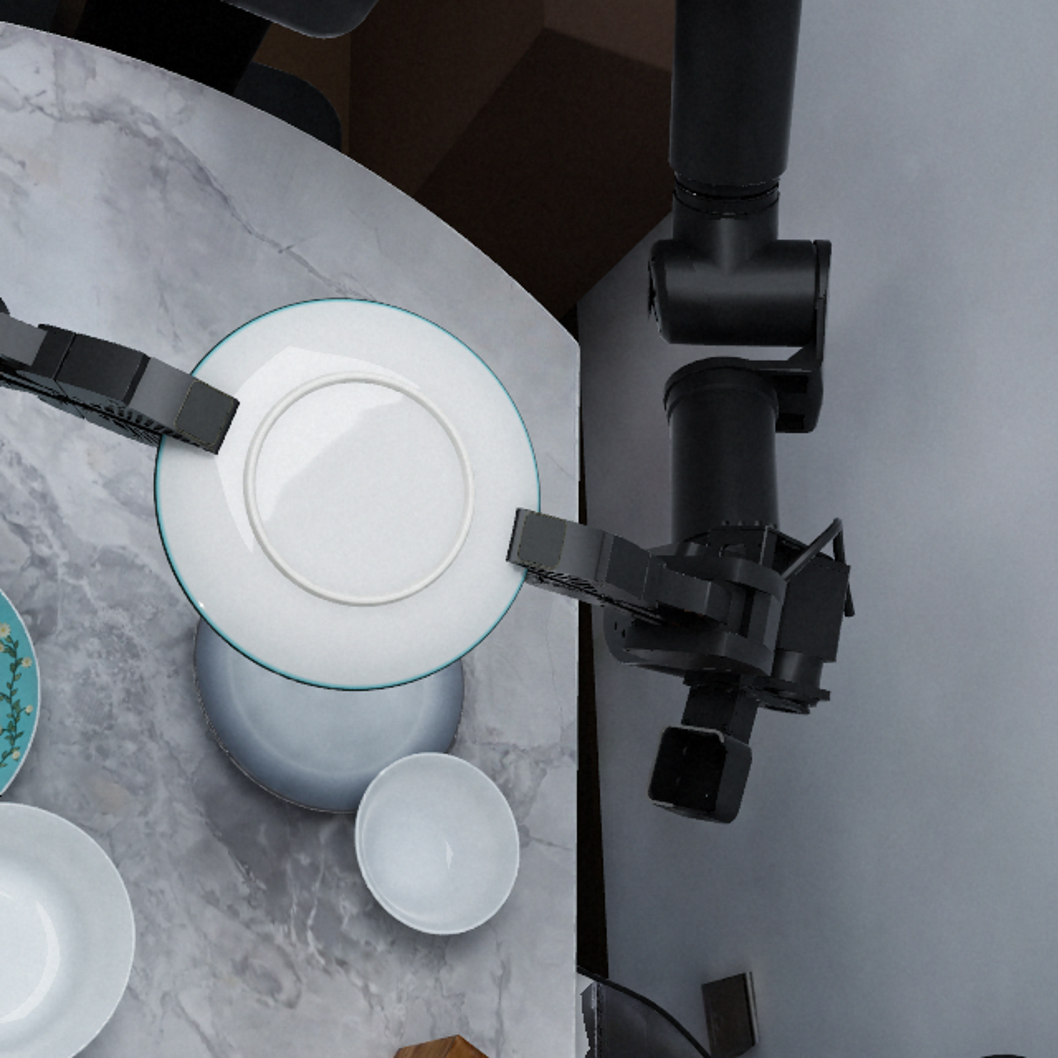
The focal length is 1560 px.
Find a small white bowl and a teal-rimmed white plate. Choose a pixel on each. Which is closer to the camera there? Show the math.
Small white bowl: at (462, 873), depth ≈ 107.4 cm
Teal-rimmed white plate: at (347, 468), depth ≈ 73.4 cm
Comparison: 73.4 < 107.4
Closer: teal-rimmed white plate
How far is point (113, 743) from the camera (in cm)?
101.4
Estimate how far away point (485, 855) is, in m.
1.070
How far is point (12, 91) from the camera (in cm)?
116.0
